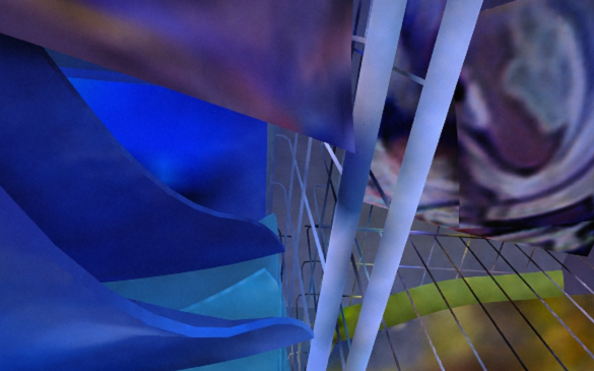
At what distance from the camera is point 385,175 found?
212 millimetres

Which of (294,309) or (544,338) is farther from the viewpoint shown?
(294,309)

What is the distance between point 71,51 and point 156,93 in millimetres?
71

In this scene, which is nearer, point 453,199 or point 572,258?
point 453,199

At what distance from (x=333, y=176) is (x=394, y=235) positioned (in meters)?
0.291

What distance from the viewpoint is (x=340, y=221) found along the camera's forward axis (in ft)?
0.258

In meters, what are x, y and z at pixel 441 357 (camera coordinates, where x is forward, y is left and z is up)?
(0.197, -0.074, -0.088)

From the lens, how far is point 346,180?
0.244 feet

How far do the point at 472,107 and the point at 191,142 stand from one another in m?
0.129

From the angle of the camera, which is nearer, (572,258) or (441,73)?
(441,73)

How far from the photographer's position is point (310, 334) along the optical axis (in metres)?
0.073

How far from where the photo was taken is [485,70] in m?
0.167

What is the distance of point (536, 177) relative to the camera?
186 millimetres

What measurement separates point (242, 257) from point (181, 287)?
0.083 ft

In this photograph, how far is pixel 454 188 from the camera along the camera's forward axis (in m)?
0.211

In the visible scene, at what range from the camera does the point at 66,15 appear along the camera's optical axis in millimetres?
40

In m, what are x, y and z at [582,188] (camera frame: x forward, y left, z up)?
(0.192, -0.143, -0.002)
